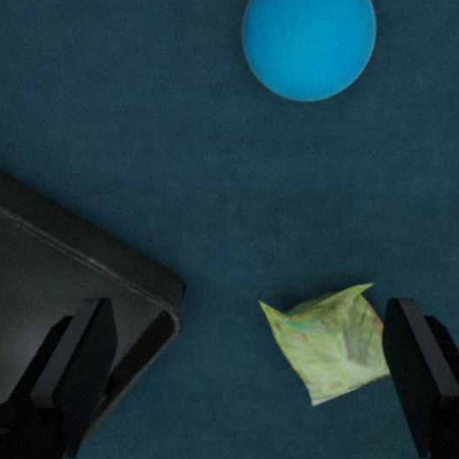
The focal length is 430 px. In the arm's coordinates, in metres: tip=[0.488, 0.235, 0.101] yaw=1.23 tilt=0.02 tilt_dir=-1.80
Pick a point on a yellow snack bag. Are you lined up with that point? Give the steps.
Yellow snack bag: at (323, 327)
Spot straight below the gripper: (257, 152)
Offset right in the picture ≈ 0.045 m
Offset up in the picture ≈ -0.110 m
Picture right, in the arm's axes = (cos(yaw), sin(yaw)) = (cos(1.23), sin(1.23)) = (0.334, 0.942)
Picture up, in the arm's axes = (-sin(yaw), cos(yaw)) = (-0.942, 0.334)
Move = offset right · picture right + offset up · picture up = 0.045 · (0.334, 0.942) + (-0.110) · (-0.942, 0.334) = (0.119, 0.006) m
Goal = tip + move = (0.488, 0.235) + (0.119, 0.006) = (0.607, 0.241) m
Length of the move = √(0.119² + 0.006²) = 0.119 m
Lined up (within 0.02 m)? 0.119 ≥ 0.02, so no
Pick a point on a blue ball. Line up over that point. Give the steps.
Blue ball: at (326, 28)
Spot straight below the gripper: (257, 152)
Offset right in the picture ≈ 0.030 m
Offset up in the picture ≈ 0.080 m
Picture right, in the arm's axes = (cos(yaw), sin(yaw)) = (cos(1.23), sin(1.23)) = (0.334, 0.942)
Picture up, in the arm's axes = (-sin(yaw), cos(yaw)) = (-0.942, 0.334)
Move = offset right · picture right + offset up · picture up = 0.030 · (0.334, 0.942) + 0.080 · (-0.942, 0.334) = (-0.065, 0.055) m
Goal = tip + move = (0.488, 0.235) + (-0.065, 0.055) = (0.423, 0.290) m
Length of the move = √((-0.065)² + 0.055²) = 0.085 m
Lined up already (within 0.02 m)? 0.085 ≥ 0.02, so no
